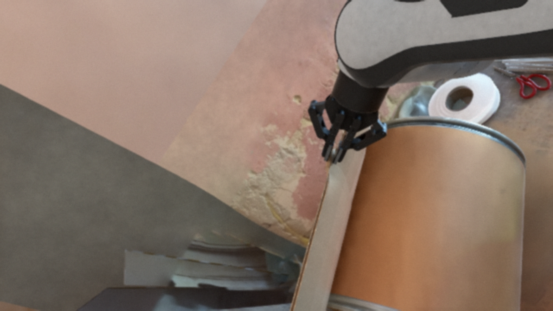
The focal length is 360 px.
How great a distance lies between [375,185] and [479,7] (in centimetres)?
57.2

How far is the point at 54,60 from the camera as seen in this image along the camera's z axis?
0.84m

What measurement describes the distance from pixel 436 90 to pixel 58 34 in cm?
116.3

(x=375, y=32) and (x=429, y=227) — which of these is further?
(x=429, y=227)

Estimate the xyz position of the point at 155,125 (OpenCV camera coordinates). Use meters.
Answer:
(-0.335, -0.082, 0.982)

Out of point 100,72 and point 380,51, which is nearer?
point 380,51

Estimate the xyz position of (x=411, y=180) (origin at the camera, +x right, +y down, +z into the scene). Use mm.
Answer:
(278, 52, 733)

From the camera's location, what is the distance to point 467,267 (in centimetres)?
64.0

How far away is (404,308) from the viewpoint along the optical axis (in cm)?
62.3

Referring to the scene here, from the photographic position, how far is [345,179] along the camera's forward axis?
682 mm

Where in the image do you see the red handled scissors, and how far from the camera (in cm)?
(511, 74), 112.4 cm

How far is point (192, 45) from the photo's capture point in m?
0.96

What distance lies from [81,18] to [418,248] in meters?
0.89

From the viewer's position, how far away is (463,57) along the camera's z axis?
0.26 m

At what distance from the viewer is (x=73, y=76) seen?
866 mm

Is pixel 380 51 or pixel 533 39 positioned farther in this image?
pixel 380 51

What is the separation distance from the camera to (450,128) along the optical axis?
76.1cm

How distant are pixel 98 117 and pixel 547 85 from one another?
1.24 m
